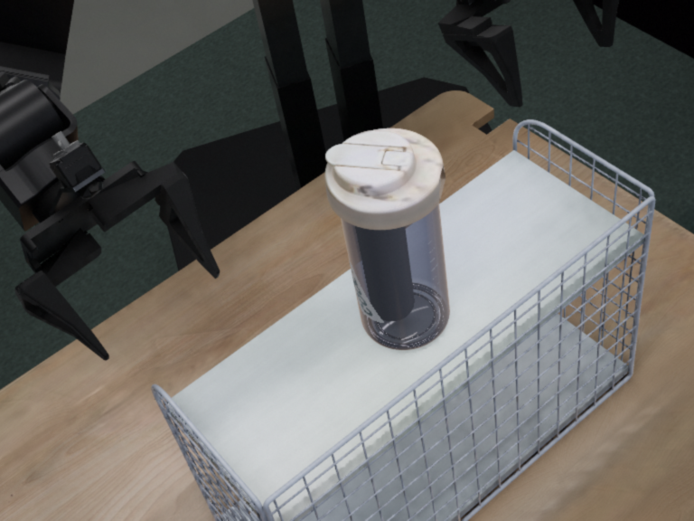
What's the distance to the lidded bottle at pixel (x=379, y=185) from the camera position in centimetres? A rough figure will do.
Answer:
Approx. 69 cm.
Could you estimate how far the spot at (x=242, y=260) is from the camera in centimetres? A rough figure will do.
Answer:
Approx. 118 cm.
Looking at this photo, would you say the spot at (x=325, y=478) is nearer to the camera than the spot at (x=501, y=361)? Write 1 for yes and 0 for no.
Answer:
1
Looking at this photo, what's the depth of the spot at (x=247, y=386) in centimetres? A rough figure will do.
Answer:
Approx. 81 cm.
